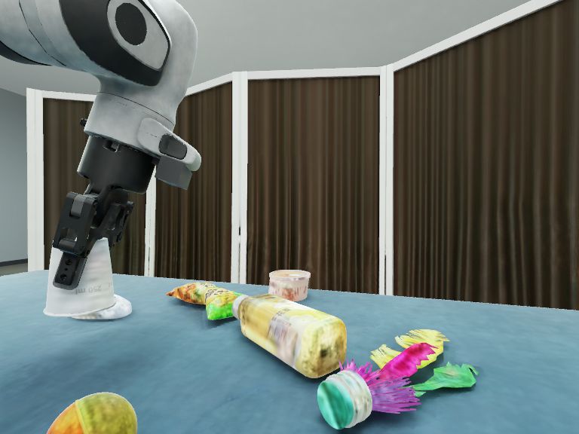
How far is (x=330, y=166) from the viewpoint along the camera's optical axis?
111.5cm

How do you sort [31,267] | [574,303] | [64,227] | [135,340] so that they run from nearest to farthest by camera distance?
[64,227] → [135,340] → [574,303] → [31,267]

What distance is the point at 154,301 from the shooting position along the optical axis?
0.590 meters

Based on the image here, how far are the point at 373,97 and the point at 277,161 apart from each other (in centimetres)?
42.9

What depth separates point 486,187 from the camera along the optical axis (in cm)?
83.8

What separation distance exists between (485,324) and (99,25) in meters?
0.615

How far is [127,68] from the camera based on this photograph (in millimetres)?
283

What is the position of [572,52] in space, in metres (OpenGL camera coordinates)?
(0.667, 0.388, -0.695)

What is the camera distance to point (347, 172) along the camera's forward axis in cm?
111.1

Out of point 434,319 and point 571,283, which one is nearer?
point 434,319

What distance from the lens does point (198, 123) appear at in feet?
4.110

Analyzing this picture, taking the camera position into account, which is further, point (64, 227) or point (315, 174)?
point (315, 174)

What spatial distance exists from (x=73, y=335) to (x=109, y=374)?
15.3 centimetres

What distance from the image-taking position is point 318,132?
1118 millimetres

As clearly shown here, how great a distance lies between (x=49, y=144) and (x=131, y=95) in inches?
53.69

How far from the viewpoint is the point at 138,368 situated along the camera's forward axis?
13.07 inches

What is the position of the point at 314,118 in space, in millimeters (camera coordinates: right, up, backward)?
(93, 373, -1118)
